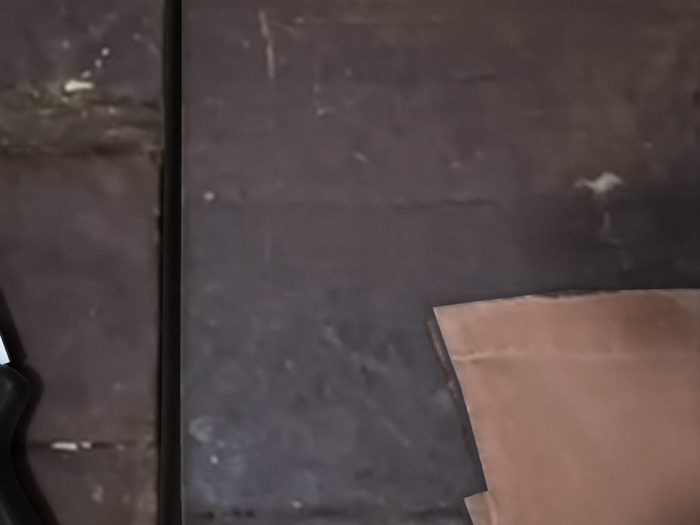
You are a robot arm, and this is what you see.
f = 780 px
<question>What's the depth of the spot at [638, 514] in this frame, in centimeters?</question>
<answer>21.5</answer>
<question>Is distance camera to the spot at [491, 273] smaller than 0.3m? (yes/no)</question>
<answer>yes</answer>
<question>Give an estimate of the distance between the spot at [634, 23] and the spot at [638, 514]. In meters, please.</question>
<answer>0.141</answer>
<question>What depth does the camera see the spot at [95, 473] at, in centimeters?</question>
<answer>21.7</answer>
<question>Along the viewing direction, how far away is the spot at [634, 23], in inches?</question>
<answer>9.0</answer>
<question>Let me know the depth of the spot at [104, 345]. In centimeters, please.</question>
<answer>21.9</answer>
